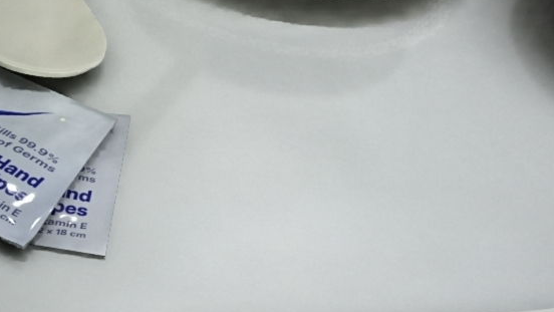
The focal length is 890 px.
[request] Now determine: the wipe packet at x=43, y=141 or the cream plastic spoon at x=42, y=41, which is farther from the camera?
[reply] cream plastic spoon
[request] Depth to the spot at pixel x=111, y=153, please. Answer in mm. Number only.
[reply] 232
[request] How far does the spot at pixel x=548, y=30 lie from the point of view of this shot (mm)? Number only.
[reply] 338
[request] Which is nearer to us in this shot, the spot at pixel x=14, y=215 or the spot at pixel x=481, y=62?
[reply] spot at pixel x=14, y=215
[request] At what distance from the camera does the spot at pixel x=421, y=184 appear (mm)? Number only.
[reply] 250
[request] How far is the cream plastic spoon at x=42, y=41 to the spot at pixel x=111, y=153 (mm)? Number only.
[reply] 52
